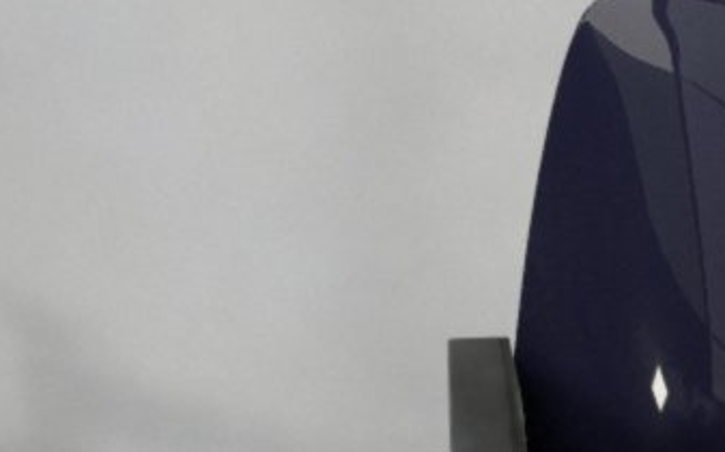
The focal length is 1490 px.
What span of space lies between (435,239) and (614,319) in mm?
327

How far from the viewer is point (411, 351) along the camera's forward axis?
1.657 feet

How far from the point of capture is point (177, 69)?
0.492m

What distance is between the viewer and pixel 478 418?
14.6cm

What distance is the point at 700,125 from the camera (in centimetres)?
14.8

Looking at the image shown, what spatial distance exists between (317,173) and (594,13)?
33.4cm

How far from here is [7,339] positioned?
1.980 ft

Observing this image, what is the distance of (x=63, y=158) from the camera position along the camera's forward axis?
0.538m

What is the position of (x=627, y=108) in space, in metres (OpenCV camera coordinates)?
(0.027, -0.012, 0.151)

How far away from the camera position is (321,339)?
0.522 meters

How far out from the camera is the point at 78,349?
0.586 meters

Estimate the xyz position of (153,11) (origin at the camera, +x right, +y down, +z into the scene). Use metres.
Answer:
(-0.068, -0.070, 0.485)

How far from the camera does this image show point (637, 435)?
14.7 centimetres

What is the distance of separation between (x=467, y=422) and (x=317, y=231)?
355 millimetres

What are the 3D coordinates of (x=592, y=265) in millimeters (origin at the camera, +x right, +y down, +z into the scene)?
(24, 4, 152)
